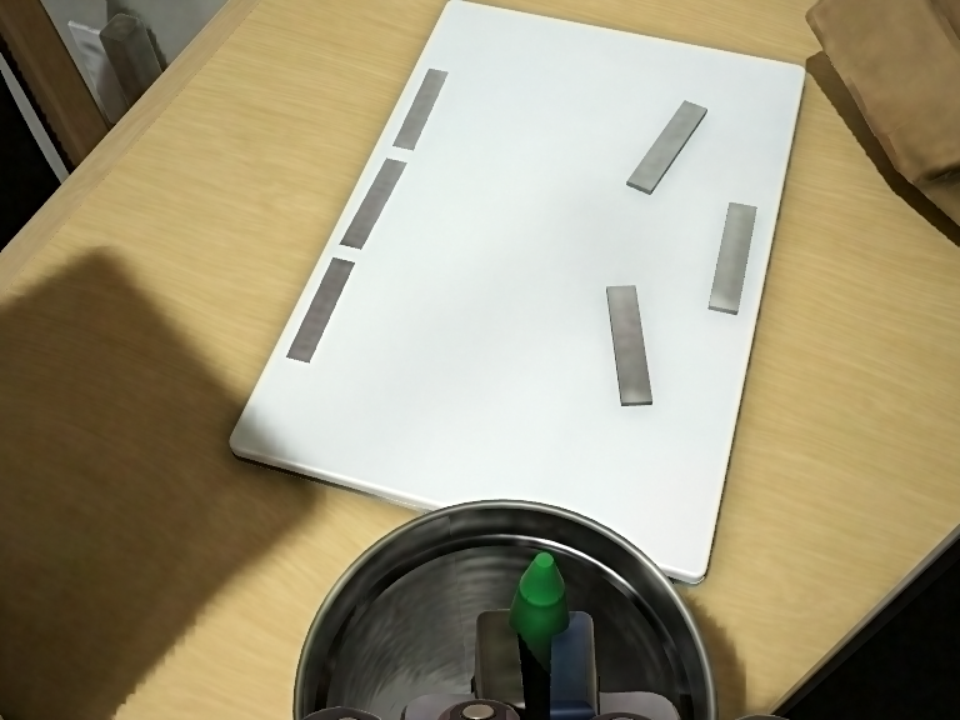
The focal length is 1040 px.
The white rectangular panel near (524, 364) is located 26.1 centimeters from the end effector's fingertips.
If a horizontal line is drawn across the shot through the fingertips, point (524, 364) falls above it.
